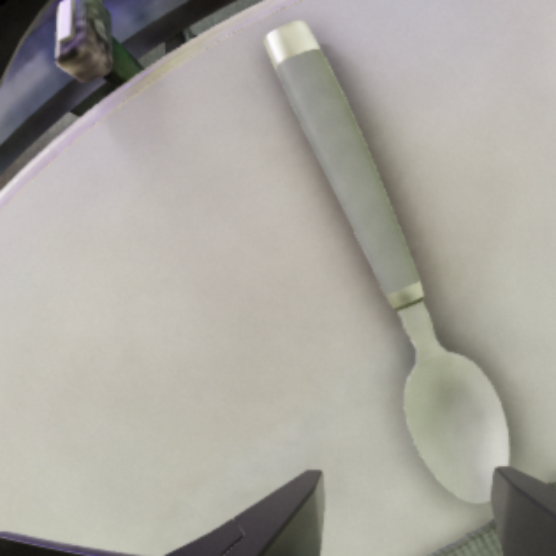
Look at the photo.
Can you tell how far the utensil at x=472, y=440 is from the camera?
About 12.5 cm.
Can you tell how far pixel x=461, y=343 is from the camera?
About 13.0 cm.
Can you tell how far pixel x=553, y=447 is from the camera?
About 12.5 cm.
Can you tell how far pixel x=261, y=373 is from the camera?
About 13.8 cm.
Can you tell how far pixel x=398, y=277 is from the camera?
About 12.0 cm.
Can you tell how far pixel x=528, y=50 is from the camera?
About 12.6 cm.
how far is it the utensil at x=472, y=440 to pixel x=398, y=277
approx 5.9 cm
